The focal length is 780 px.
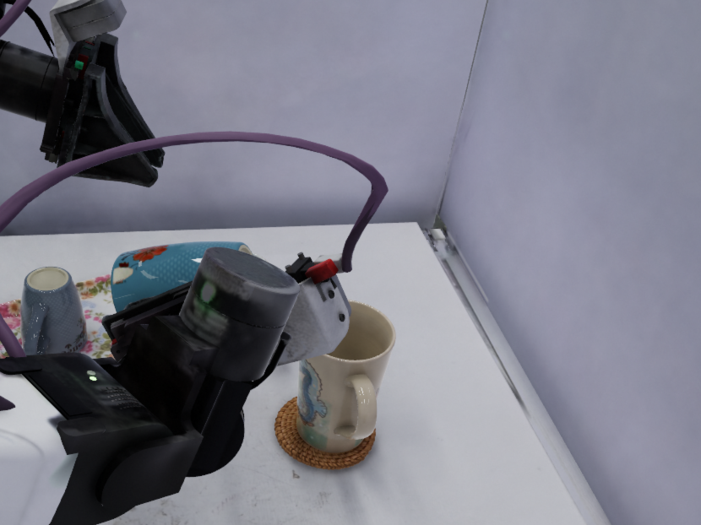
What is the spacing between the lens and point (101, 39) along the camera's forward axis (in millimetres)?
685

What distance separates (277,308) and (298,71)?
70.4 centimetres

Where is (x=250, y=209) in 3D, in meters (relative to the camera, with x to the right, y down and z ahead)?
(-0.150, -0.079, 1.172)

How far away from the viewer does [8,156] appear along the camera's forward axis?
40.76 inches

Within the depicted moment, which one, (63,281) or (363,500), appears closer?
(363,500)

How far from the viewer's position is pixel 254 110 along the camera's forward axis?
3.535 ft

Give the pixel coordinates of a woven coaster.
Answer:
(284, 417)

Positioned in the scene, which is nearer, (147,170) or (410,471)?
(147,170)

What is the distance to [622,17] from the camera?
77.0 centimetres

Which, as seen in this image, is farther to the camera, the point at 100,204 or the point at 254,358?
the point at 100,204

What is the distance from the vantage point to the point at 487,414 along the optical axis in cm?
88.6

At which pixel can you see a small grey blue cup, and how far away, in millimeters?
[58,322], 839 millimeters

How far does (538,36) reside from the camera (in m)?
0.932

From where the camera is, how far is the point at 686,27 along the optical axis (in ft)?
2.231

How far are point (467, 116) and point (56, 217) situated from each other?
1.987 ft

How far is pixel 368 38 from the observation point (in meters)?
1.054

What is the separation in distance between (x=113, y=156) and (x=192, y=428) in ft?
0.485

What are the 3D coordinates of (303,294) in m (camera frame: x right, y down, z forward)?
(-0.031, 0.021, 0.512)

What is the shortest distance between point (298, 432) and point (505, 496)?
0.738 ft
